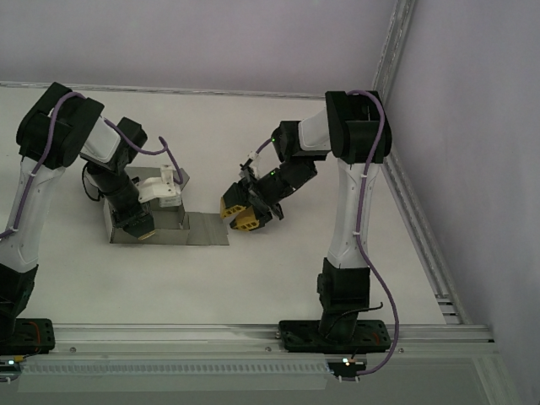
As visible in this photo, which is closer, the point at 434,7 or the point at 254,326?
the point at 254,326

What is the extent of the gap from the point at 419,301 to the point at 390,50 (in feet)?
2.24

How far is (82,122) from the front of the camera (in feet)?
8.98

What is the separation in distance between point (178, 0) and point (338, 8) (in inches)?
13.68

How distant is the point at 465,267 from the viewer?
332.3 cm

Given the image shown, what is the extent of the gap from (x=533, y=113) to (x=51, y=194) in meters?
0.88

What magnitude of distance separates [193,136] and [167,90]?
183 mm

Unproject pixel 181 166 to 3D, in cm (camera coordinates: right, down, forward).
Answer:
(-17.5, -7.1, 340.3)

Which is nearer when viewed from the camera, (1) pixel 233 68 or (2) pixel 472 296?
(2) pixel 472 296

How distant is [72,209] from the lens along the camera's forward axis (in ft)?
10.60

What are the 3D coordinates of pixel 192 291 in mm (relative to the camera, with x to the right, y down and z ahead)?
(-141, 162, 3115)

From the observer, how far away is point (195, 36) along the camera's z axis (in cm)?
357.7

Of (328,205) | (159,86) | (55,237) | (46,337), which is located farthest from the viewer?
(159,86)

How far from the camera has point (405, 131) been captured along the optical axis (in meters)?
3.64

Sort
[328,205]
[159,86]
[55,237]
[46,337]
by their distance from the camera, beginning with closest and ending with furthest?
[46,337] → [55,237] → [328,205] → [159,86]

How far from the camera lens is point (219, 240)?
10.636 feet

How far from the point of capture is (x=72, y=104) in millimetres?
2798

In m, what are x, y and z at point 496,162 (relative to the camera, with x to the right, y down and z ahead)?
(0.423, -0.075, 3.193)

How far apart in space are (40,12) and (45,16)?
1.4cm

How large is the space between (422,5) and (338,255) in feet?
2.61

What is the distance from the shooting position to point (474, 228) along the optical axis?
10.773ft

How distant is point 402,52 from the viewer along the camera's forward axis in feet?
12.04

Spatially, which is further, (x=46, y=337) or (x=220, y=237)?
(x=220, y=237)
